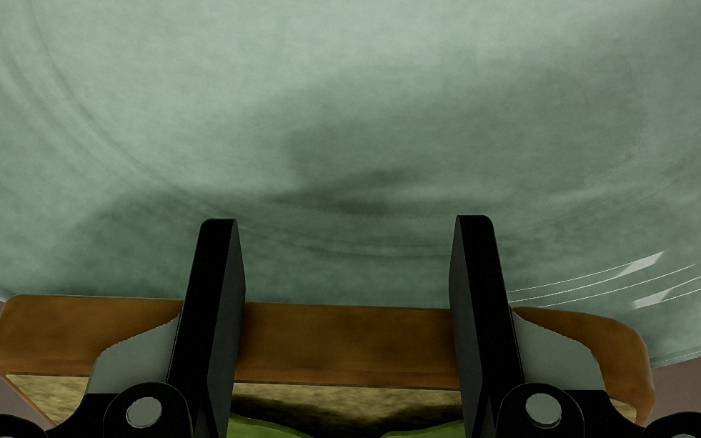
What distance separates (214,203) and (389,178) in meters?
0.042

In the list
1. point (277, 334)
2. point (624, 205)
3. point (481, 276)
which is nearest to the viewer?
point (481, 276)

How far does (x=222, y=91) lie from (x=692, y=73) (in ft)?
0.280

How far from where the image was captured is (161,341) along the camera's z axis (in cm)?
12.2

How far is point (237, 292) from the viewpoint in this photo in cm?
14.3

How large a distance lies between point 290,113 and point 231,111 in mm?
12

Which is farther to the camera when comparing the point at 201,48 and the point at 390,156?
the point at 390,156

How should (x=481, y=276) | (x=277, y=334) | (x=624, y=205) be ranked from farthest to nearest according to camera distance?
(x=624, y=205) > (x=277, y=334) > (x=481, y=276)

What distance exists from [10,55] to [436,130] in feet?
0.262

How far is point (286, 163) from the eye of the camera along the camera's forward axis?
160mm

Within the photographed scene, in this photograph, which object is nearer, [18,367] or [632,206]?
[18,367]

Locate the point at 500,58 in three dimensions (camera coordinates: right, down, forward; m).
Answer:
(0.026, -0.028, 0.132)

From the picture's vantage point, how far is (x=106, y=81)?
5.59 inches

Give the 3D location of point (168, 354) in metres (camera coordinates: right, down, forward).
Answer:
(-0.029, 0.022, 0.120)

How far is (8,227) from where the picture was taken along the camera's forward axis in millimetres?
158

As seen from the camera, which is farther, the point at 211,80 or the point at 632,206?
the point at 632,206

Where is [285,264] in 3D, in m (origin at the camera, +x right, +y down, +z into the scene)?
(-0.017, 0.012, 0.192)

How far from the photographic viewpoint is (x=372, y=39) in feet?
0.422

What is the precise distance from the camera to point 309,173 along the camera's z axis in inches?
6.39

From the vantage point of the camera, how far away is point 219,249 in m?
0.133

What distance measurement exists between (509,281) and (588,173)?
42 mm

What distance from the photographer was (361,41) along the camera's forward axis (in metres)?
0.129

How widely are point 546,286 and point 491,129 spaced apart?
0.058 meters
